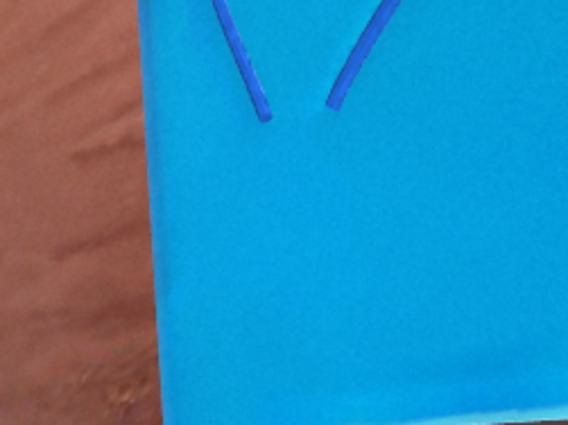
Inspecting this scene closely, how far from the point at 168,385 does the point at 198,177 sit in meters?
0.081

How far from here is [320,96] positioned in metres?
0.281

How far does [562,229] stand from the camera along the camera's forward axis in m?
0.211

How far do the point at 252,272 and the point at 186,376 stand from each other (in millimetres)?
51

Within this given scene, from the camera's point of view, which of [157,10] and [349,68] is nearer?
[349,68]

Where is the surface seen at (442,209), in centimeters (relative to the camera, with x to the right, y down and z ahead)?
(4.6, -0.1, 23.9)

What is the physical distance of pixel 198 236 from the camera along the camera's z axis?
31.7cm

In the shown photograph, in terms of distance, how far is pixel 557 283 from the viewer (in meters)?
0.210

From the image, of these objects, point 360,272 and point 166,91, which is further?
point 166,91

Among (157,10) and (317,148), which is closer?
(317,148)

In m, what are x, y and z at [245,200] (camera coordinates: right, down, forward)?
(-0.014, -0.004, 0.300)

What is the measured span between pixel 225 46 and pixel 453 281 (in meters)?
0.140

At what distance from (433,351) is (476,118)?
0.068m

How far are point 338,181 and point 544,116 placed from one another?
7.3 centimetres

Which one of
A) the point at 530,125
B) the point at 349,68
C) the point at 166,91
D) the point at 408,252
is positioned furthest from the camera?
the point at 166,91

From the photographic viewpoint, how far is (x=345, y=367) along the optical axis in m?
0.256

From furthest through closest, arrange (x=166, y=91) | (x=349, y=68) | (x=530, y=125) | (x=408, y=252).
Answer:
(x=166, y=91)
(x=349, y=68)
(x=408, y=252)
(x=530, y=125)

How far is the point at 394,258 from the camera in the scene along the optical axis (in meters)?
0.249

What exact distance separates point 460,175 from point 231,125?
10.5cm

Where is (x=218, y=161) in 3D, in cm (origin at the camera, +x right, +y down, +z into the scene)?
(-2.4, -1.9, 31.5)

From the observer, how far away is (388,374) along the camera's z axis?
9.60 inches

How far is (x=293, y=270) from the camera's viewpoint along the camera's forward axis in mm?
278

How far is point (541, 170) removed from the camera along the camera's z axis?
0.716 ft
